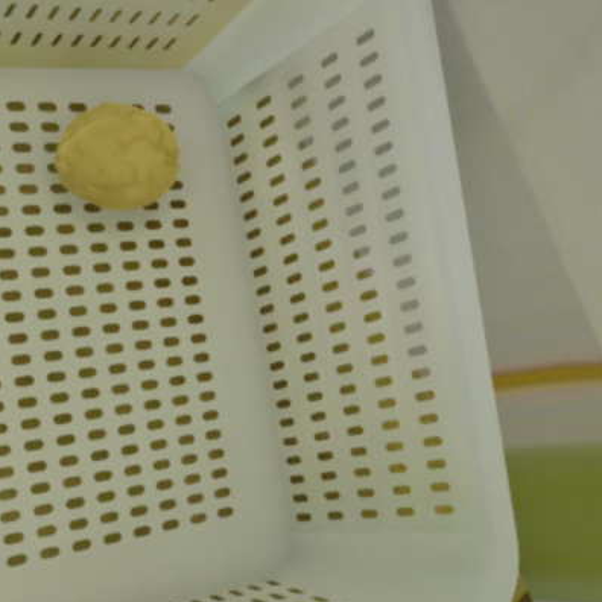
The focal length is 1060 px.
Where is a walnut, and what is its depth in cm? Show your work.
Position in the image: (99, 139)
Edges: (64, 133), (174, 182)
Size in the image = sqrt((174 - 64)**2 + (182 - 133)**2) = 120 px
Physical size ~ 4.3 cm
Distance = focal length * physical size / size in the image = 1060 * 4.3 / 120 = 38.0 cm
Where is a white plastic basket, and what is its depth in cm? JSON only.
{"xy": [418, 561], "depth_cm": 37.8}
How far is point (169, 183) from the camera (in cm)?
38.2
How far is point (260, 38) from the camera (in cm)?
40.6
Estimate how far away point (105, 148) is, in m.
0.363
